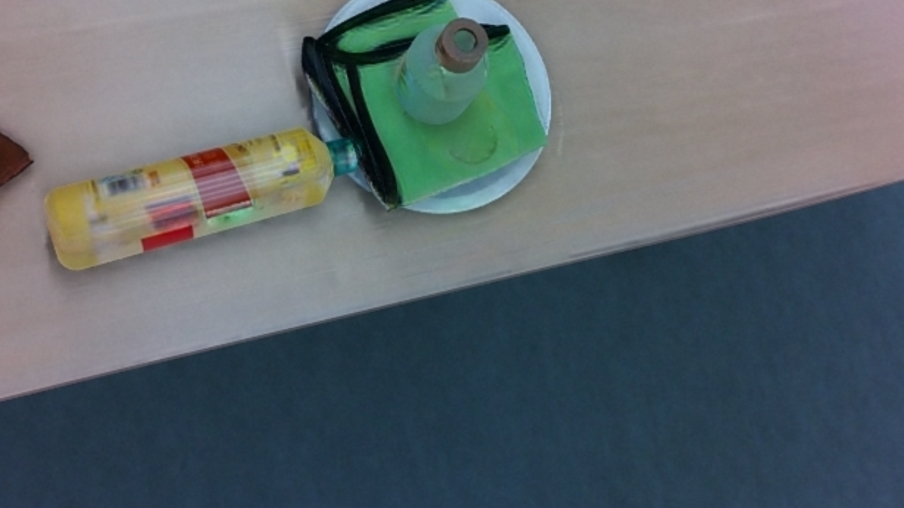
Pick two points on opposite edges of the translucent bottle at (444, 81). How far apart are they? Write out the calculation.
Physical span ≈ 6.3 cm
Opposite edges: (406, 53), (471, 101)
Span in pixels = √((471 − 406)² + (101 − 53)²) = 81 px
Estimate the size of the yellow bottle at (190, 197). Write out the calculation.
Physical span ≈ 20.7 cm
Opposite edges: (49, 233), (332, 161)
Span in pixels = √((332 − 49)² + (233 − 161)²) = 292 px
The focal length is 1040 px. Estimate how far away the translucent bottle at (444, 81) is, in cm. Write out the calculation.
Distance = focal length × physical span ÷ span in pixels = 1040 × 6.3 ÷ 81 = 80.9 cm
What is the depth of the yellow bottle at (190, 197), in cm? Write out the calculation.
Distance = focal length × physical span ÷ span in pixels = 1040 × 20.7 ÷ 292 = 73.7 cm
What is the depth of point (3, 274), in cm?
75.7
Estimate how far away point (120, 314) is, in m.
0.77
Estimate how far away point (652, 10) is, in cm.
93.8
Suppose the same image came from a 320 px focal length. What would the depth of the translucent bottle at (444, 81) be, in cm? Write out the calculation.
Distance = focal length × physical span ÷ span in pixels = 320 × 6.3 ÷ 81 = 24.9 cm
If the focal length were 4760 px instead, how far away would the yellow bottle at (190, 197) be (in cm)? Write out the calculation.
Distance = focal length × physical span ÷ span in pixels = 4760 × 20.7 ÷ 292 = 337.4 cm
